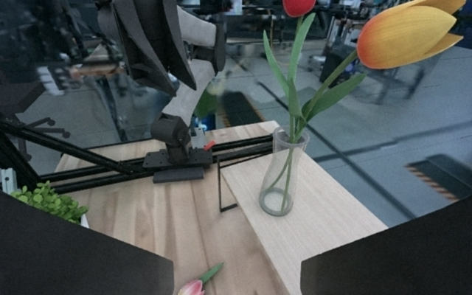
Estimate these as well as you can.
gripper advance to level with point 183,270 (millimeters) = 298
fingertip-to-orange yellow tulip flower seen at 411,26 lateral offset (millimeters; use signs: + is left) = -88
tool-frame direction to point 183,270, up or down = down
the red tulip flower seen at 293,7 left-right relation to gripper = right
